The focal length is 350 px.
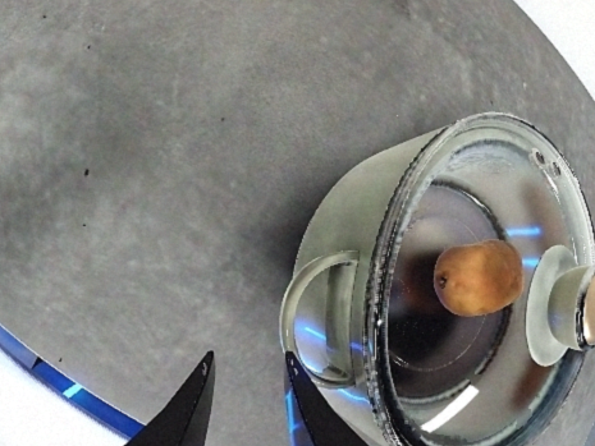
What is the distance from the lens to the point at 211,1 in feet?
0.942

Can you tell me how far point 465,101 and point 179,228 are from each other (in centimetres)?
34.3

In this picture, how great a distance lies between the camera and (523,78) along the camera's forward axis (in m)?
0.420

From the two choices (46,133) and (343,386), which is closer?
(343,386)

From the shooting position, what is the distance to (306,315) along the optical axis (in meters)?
0.218

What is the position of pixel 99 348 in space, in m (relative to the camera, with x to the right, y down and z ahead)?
(-0.153, 0.101, 0.232)

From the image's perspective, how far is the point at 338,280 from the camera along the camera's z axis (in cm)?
18.1

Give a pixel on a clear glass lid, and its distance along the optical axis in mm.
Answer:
(494, 194), 164 mm

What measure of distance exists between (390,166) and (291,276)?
0.132 meters

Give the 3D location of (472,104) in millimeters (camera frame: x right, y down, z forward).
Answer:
(214, -139, 372)

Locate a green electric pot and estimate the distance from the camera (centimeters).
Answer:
[343, 289], 17.6 centimeters

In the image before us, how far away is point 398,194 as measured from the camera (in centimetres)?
16.3

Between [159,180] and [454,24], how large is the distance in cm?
41.4

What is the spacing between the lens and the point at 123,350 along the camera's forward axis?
9.38 inches

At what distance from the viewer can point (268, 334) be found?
0.275 meters

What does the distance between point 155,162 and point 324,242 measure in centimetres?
14.9

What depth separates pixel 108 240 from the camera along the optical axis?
0.243 meters

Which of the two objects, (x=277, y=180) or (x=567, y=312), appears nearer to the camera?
(x=567, y=312)

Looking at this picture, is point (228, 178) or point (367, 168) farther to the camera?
point (228, 178)
